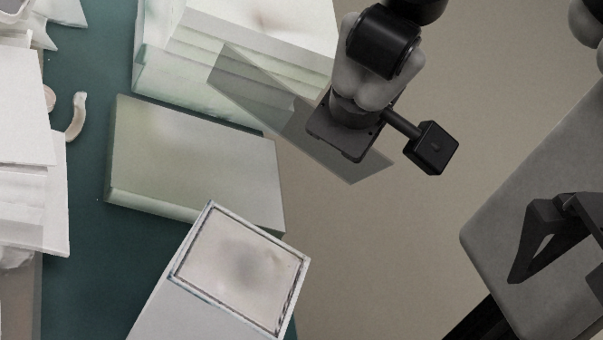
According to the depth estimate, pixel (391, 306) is 2304 mm from the camera.
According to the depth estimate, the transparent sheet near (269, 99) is 1021 mm from the camera.
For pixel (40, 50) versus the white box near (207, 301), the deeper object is pixel (40, 50).
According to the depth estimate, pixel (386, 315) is 2269 mm from the camera.
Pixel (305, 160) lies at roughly 2561 mm from the camera.
